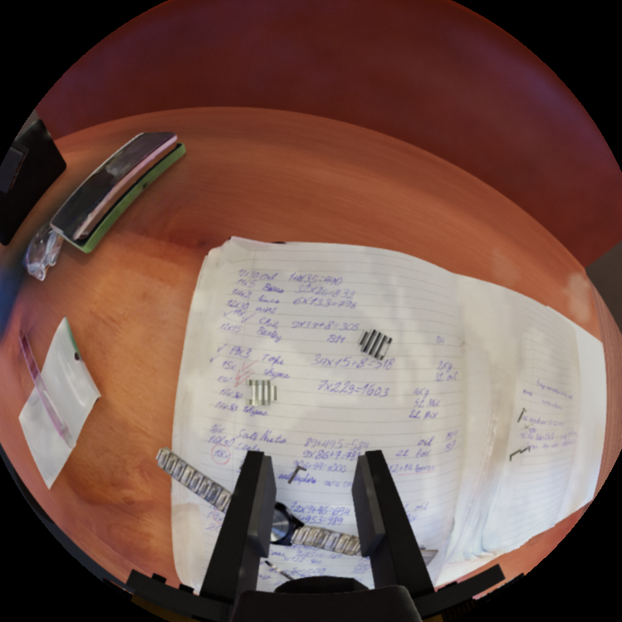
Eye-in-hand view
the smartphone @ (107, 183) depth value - 14.1 centimeters
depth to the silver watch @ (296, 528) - 8.5 centimeters
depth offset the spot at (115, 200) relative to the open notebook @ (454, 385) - 3.4 centimeters
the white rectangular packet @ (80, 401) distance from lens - 9.7 centimeters
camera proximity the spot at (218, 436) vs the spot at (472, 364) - the spot at (218, 436)
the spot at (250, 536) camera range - 4.5 centimeters
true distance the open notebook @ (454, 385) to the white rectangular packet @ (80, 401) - 24.6 centimeters
